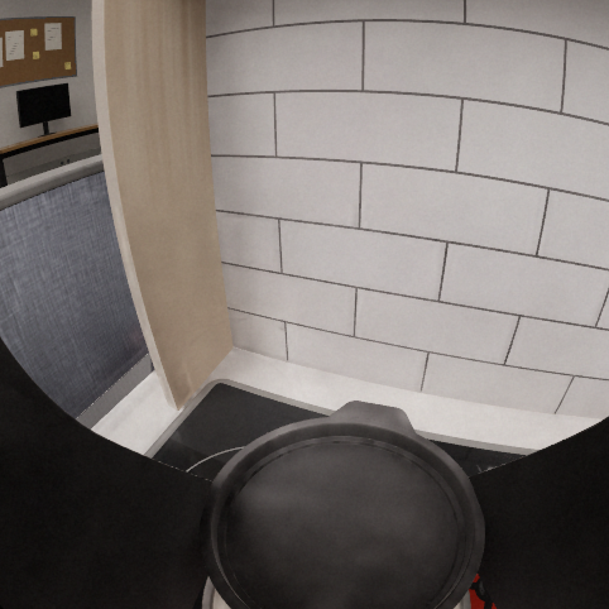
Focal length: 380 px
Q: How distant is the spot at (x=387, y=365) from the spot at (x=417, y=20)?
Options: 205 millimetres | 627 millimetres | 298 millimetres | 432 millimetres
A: 205 millimetres
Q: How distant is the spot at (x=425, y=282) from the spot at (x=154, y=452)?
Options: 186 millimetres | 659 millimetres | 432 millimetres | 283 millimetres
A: 186 millimetres
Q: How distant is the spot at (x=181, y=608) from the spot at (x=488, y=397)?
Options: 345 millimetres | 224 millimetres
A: 224 millimetres
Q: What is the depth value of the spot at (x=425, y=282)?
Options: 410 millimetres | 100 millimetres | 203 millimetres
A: 203 millimetres
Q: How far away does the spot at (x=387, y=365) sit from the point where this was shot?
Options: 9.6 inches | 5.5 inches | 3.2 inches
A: 9.6 inches
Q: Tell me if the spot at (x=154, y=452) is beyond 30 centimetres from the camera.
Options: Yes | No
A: No
